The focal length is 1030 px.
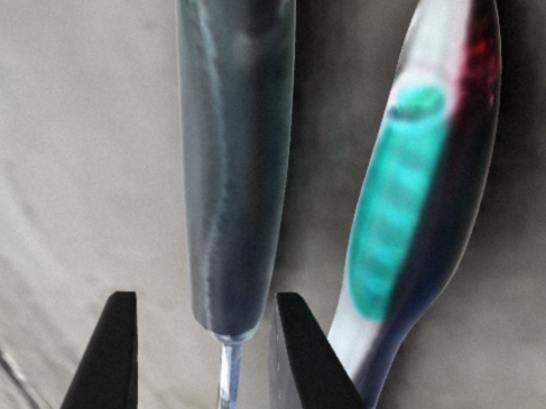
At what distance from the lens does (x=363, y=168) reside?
0.13 m

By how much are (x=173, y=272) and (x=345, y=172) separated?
36mm

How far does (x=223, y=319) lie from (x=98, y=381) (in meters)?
0.03

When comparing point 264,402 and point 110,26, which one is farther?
point 264,402

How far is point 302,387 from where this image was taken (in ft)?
0.36

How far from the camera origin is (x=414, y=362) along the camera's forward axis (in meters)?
0.16

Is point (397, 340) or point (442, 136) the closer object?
point (442, 136)

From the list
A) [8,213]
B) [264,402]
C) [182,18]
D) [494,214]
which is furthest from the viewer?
[264,402]

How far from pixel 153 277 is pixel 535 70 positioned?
68 mm

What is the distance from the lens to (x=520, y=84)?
11.6 cm

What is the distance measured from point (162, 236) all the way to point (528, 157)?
53mm

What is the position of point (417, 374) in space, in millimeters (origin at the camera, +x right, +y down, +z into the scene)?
(22, 26, 160)

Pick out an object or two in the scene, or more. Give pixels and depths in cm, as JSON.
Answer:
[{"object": "screwdriver", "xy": [240, 6], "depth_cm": 10.0}]

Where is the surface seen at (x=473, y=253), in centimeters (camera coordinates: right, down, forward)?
(2.6, 0.6, 13.8)

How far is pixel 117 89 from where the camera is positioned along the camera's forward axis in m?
0.13

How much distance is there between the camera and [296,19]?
11.5 cm

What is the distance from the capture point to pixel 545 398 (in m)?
0.16

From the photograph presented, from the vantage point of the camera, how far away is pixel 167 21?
0.12 m
